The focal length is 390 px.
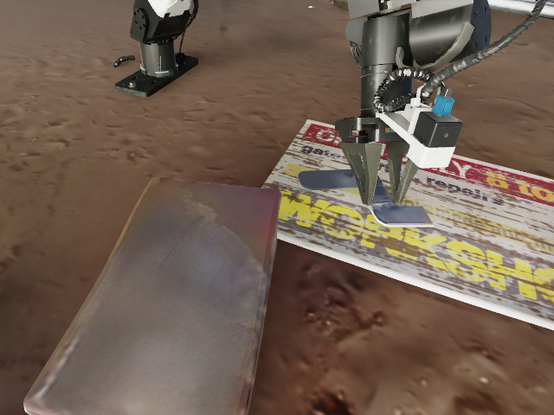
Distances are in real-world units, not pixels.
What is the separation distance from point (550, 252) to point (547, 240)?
0.073 ft

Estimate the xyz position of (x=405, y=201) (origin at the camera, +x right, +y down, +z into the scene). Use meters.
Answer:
(0.167, -0.007, 0.512)

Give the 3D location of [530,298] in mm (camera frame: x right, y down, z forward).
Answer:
(262, 94, 406)

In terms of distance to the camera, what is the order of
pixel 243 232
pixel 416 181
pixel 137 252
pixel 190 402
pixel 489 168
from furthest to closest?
pixel 489 168 > pixel 416 181 > pixel 243 232 > pixel 137 252 > pixel 190 402

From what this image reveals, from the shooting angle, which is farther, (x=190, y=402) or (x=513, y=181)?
(x=513, y=181)

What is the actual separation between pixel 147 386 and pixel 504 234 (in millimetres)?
440

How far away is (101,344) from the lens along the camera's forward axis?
25.0 centimetres

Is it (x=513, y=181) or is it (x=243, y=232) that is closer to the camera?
(x=243, y=232)

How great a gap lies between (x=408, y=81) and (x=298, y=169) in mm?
186

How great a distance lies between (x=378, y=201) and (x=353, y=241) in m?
0.067

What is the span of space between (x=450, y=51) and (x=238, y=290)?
28.7 centimetres

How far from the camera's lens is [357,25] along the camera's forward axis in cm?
43.9

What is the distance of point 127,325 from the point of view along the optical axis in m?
0.262

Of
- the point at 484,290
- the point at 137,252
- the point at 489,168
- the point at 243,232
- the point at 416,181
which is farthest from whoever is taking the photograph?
the point at 489,168

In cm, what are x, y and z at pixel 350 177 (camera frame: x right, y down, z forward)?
(9.3, -3.8, 50.2)

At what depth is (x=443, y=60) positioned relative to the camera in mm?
372

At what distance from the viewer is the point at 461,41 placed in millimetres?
355

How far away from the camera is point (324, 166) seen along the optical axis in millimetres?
561

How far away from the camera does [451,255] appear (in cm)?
44.4

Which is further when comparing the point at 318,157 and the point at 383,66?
the point at 318,157

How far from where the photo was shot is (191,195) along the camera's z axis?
0.373 meters

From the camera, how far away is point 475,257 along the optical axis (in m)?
0.445

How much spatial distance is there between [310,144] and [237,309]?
375 millimetres
